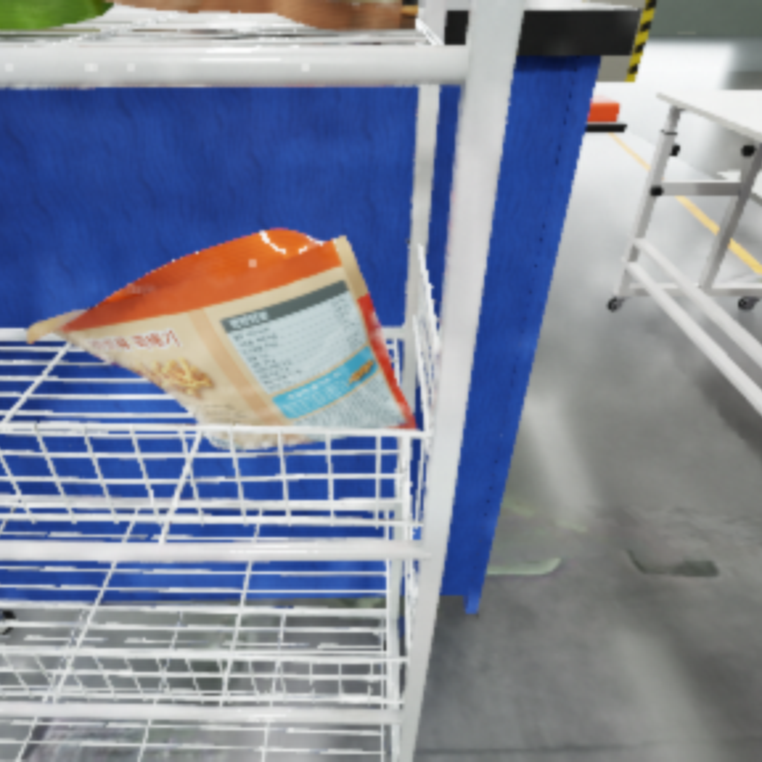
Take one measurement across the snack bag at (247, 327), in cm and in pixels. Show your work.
Actual size ~ 16.5 cm
Edge pixels: (42, 322), (383, 331)
Size in the image = sqrt((383 - 42)**2 + (331 - 322)**2) = 341 px
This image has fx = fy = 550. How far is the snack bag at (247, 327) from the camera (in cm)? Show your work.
Depth = focal length * actual size / size in the image = 550 * 16.5 / 341 = 26.6 cm
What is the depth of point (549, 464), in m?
1.278
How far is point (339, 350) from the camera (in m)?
0.285
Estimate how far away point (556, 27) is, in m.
0.440
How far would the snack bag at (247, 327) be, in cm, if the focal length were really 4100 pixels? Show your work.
Depth = focal length * actual size / size in the image = 4100 * 16.5 / 341 = 198.4 cm
